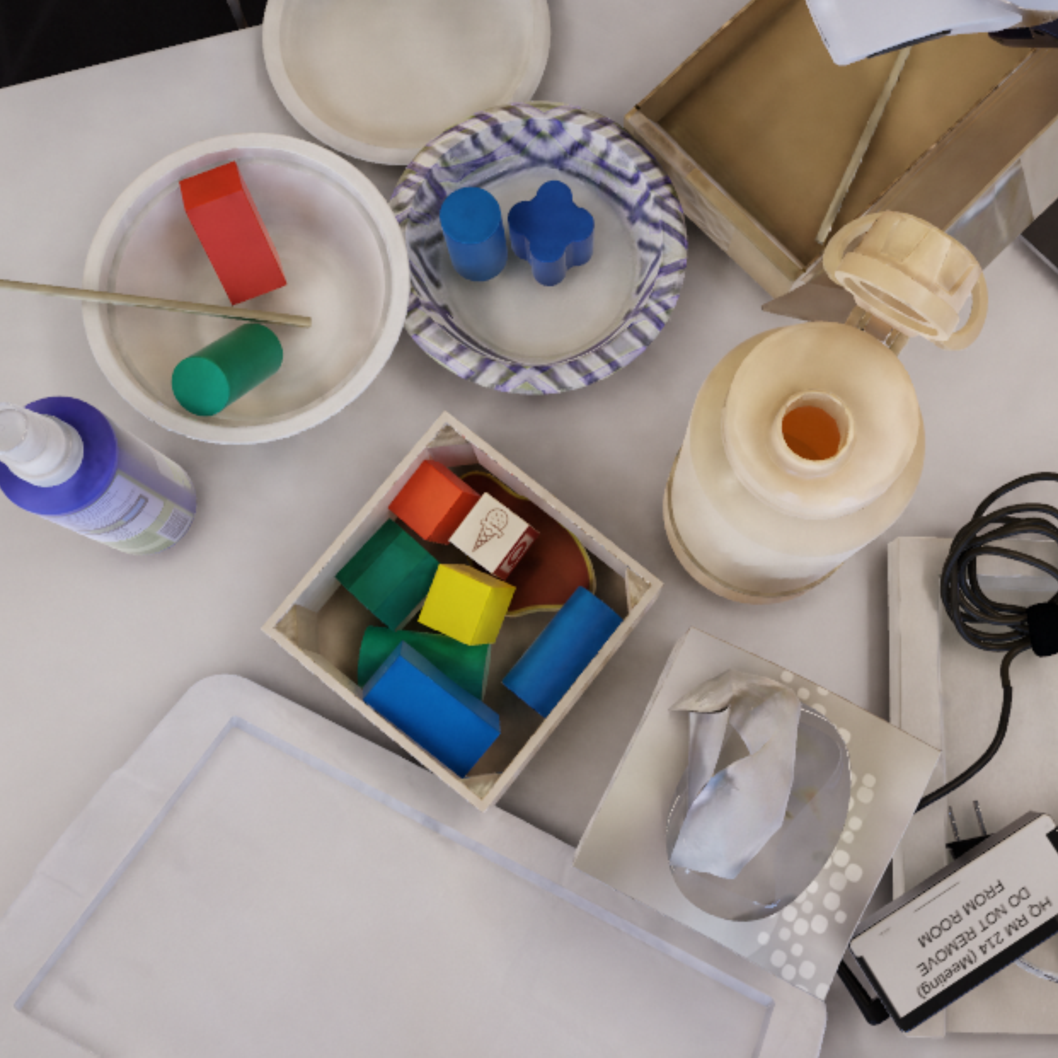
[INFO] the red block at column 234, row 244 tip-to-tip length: 6.5 cm
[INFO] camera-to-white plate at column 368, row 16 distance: 81.7 cm
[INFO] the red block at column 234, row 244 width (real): 3.1 cm
